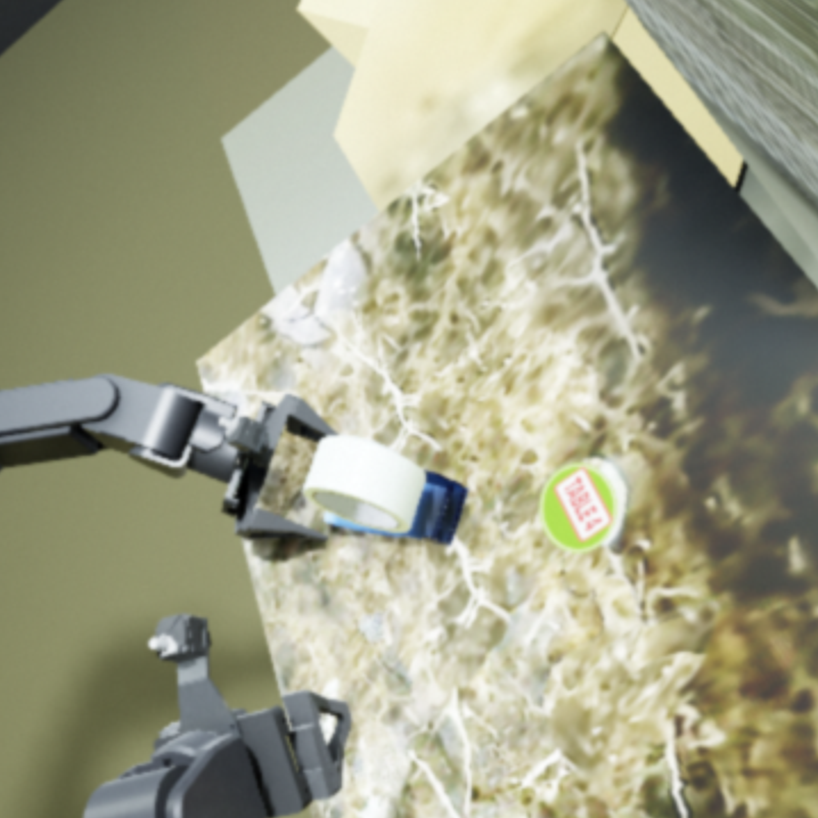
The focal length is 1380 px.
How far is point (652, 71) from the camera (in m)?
1.970
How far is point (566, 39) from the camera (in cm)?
187.9
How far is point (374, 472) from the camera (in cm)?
116.3
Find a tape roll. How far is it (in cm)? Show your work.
Location: (390, 495)
Edge pixels: (312, 466), (419, 501)
Size in pixels = sqrt((419 - 312)**2 + (501 - 466)**2) = 113 px
Physical size ~ 9.7 cm
Distance = focal length * physical size / size in pixels = 1380 * 9.7 / 113 = 118.5 cm
